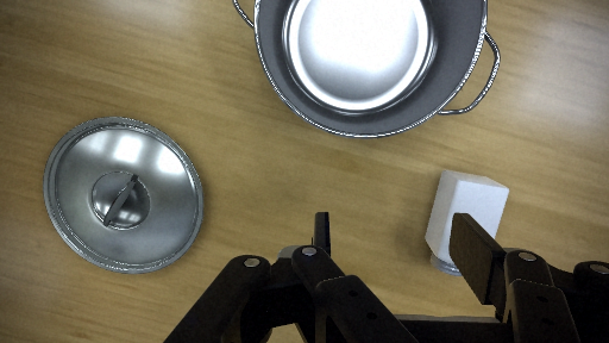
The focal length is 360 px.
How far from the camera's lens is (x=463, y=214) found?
0.504ft

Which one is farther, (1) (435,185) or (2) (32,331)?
(2) (32,331)

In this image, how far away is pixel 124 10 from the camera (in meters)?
0.243

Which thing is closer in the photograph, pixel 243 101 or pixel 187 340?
pixel 187 340

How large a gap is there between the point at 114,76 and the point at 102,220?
106 millimetres

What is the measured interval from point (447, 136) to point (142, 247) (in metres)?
0.242

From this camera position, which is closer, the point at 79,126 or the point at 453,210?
the point at 453,210

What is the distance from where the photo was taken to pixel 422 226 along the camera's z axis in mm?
267

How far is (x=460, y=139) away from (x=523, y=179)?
5.5 centimetres

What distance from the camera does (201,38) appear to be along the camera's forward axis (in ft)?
0.803

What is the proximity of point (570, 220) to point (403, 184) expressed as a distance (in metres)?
0.125

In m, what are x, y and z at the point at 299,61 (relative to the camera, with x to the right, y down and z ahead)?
(-0.004, -0.075, 0.244)

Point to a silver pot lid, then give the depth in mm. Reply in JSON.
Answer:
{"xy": [142, 175], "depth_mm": 258}

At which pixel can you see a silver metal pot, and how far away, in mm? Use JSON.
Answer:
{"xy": [359, 56], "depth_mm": 241}

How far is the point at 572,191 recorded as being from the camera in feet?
0.842

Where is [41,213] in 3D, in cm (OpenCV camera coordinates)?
(-20.6, 3.3, 27.9)

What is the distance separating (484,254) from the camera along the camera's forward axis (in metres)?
0.129

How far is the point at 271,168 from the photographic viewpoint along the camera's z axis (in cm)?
26.3

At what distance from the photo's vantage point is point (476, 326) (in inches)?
3.48
